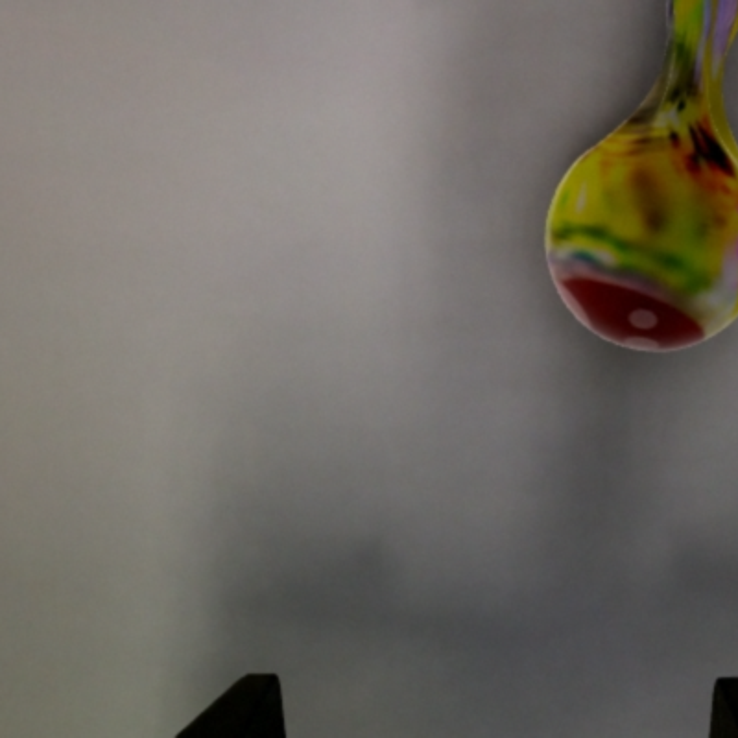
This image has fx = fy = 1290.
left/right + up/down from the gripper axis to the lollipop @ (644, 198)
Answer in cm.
Move 1.5 centimeters to the right and 3.4 centimeters up.

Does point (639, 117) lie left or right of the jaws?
I'm going with right.

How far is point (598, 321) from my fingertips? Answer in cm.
Around 5.0 centimeters, I'd say.

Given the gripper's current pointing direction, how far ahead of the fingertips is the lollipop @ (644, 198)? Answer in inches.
1.7 inches forward.

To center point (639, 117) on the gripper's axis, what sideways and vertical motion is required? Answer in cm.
The in-plane displacement from the gripper axis to point (639, 117) amounts to 1.5 centimeters to the right and 3.9 centimeters up.

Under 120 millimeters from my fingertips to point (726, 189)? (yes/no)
yes

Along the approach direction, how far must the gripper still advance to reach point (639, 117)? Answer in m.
0.056 meters along the approach axis.

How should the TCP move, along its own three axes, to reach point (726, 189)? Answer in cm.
The fingertips will meet point (726, 189) after a gripper-frame move of 2.4 centimeters to the right, 3.4 centimeters up and 4.7 centimeters forward.

